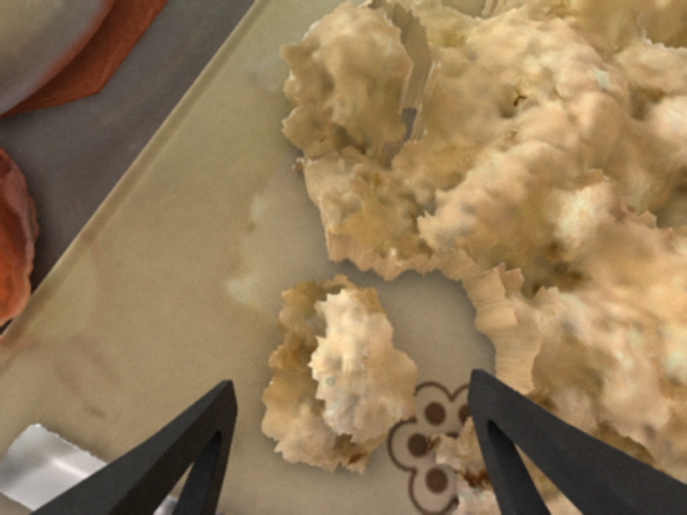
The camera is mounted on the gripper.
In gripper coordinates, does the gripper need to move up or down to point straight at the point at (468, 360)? down
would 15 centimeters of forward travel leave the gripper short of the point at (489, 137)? nope
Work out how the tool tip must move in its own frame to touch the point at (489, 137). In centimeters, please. right 6.8, then up 7.3, then forward 8.4
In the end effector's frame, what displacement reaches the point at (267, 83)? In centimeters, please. left 4.7, then up 10.0, then forward 14.6
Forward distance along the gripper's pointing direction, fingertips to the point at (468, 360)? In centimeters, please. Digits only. 4.3
